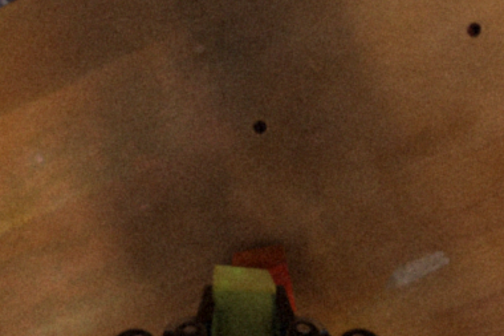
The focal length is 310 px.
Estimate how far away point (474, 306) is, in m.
0.226
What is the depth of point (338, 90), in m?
0.215
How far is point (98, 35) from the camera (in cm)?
21.5
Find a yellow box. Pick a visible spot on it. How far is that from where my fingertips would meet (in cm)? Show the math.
Where the fingertips would meet: at (243, 303), depth ≈ 15.9 cm
Yellow box: at (250, 308), depth ≈ 13.6 cm
Ahead = object depth - fingertip depth = 13.6 - 15.9 = -2.3 cm
Right of the fingertips ≈ 0.2 cm
Down from the fingertips ≈ -0.7 cm
Total distance = √(ahead² + right² + down²) = √((-2.3)² + 0.2² + (-0.7)²) = 2.4 cm
